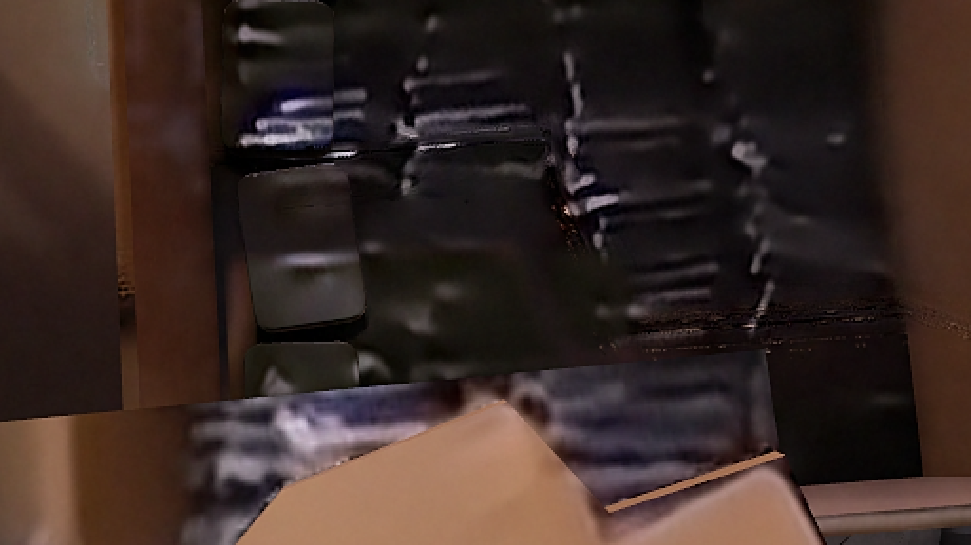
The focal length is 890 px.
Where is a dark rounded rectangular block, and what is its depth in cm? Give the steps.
Position in the image: (282, 107)
Edges: (277, 0), (277, 157)
Size in pixels = 157 - 0 = 157 px
Actual size ~ 9.0 cm
Depth = focal length * actual size / size in pixels = 890 * 9.0 / 157 = 51.0 cm
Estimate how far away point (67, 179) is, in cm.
98.8
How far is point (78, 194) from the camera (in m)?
0.987
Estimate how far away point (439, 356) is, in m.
0.495
